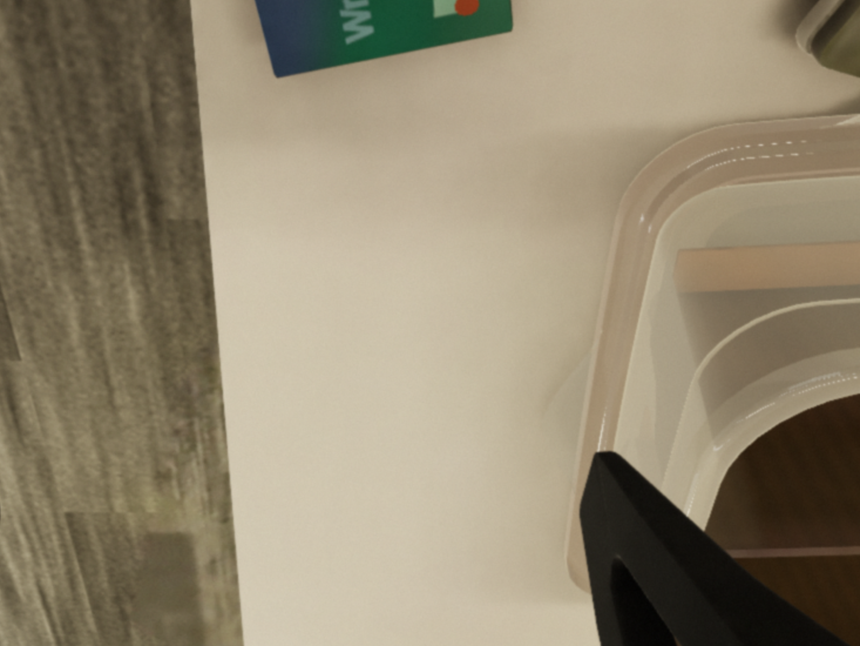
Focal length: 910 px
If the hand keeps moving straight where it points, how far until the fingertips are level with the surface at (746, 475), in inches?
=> 3.9 inches or so.
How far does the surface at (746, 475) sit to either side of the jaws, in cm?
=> Looks like 14.0 centimeters right.
